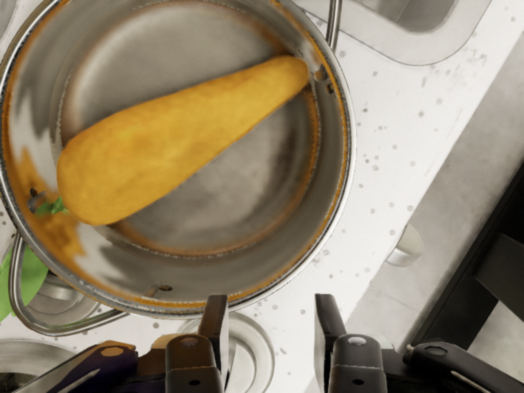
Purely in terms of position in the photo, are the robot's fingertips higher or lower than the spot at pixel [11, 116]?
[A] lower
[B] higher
[A] lower
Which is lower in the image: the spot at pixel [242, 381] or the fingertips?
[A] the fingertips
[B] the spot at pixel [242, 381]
[B] the spot at pixel [242, 381]
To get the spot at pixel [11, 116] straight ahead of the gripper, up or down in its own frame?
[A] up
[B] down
[A] up
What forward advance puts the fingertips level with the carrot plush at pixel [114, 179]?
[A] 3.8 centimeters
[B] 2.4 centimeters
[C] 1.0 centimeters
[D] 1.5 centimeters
[A] 3.8 centimeters
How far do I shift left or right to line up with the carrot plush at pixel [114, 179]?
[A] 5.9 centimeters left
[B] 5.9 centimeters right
[A] 5.9 centimeters left
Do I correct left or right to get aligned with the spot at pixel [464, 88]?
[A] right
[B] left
[A] right
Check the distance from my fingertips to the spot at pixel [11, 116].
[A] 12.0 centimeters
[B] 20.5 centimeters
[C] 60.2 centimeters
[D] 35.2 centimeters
[A] 12.0 centimeters
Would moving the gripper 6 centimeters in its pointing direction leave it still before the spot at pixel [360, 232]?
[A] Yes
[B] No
[A] Yes
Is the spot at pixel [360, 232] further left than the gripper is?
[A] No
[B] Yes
[A] No
